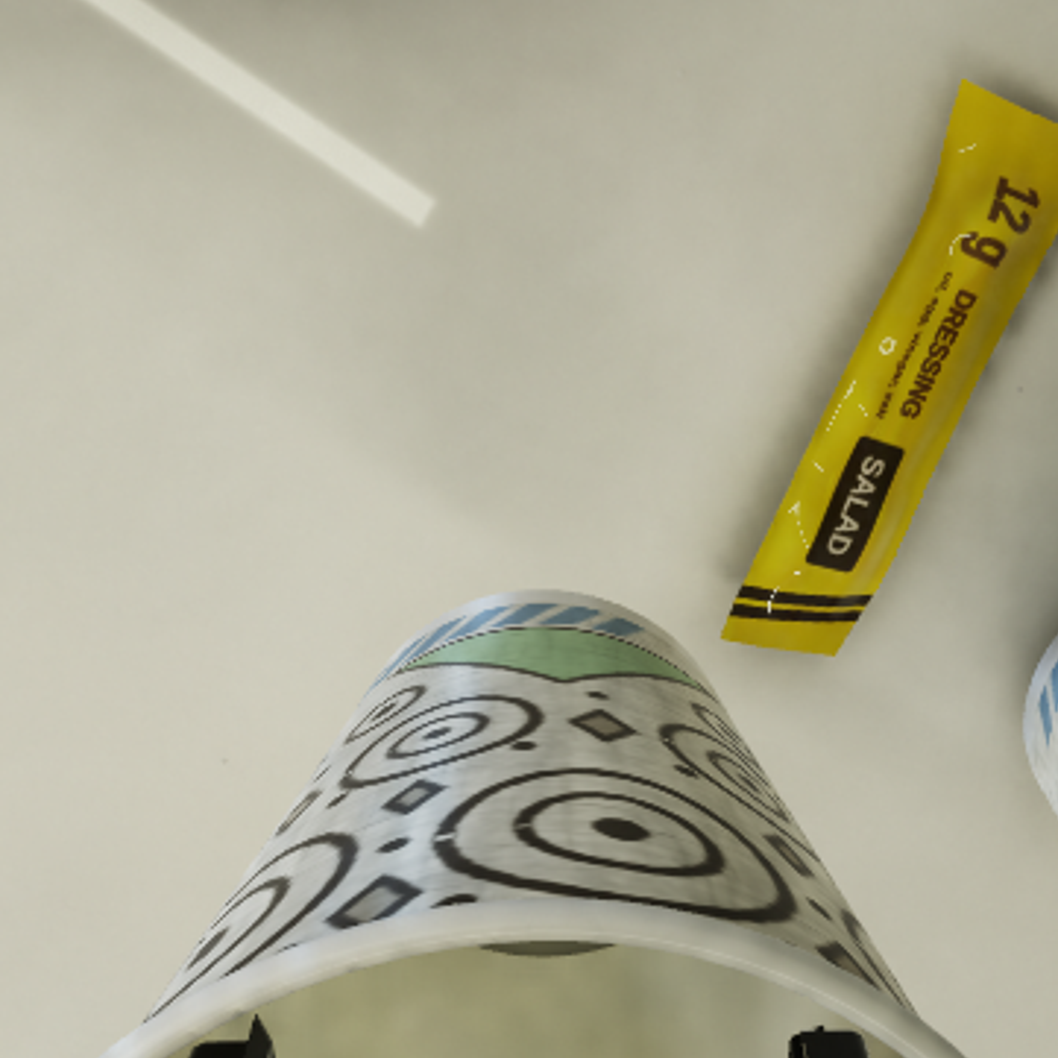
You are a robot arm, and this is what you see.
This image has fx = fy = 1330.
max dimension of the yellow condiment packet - 108 mm
